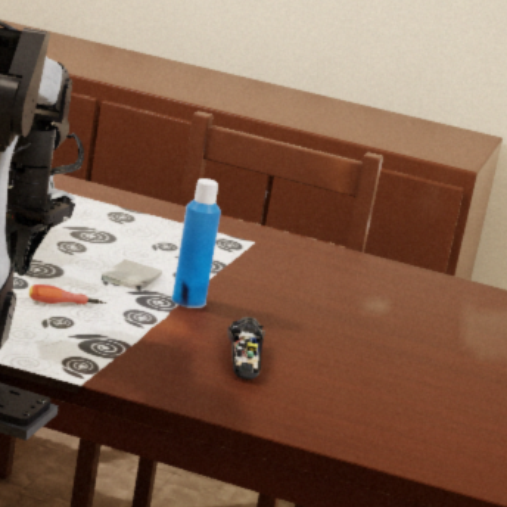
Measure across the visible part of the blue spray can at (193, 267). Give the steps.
Actual size: about 16.3 cm
Edges: (187, 307), (204, 203)
Size in pixels = sqrt((204 - 187)^2 + (307 - 203)^2) = 105 px
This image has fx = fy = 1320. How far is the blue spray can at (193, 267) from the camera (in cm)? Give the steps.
Distance = focal length * actual size / size in pixels = 1320 * 16.3 / 105 = 204.9 cm
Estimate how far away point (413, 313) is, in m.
2.135
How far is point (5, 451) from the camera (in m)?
2.968
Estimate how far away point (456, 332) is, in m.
2.087
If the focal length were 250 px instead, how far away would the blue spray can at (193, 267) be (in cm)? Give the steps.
Distance = focal length * actual size / size in pixels = 250 * 16.3 / 105 = 38.8 cm
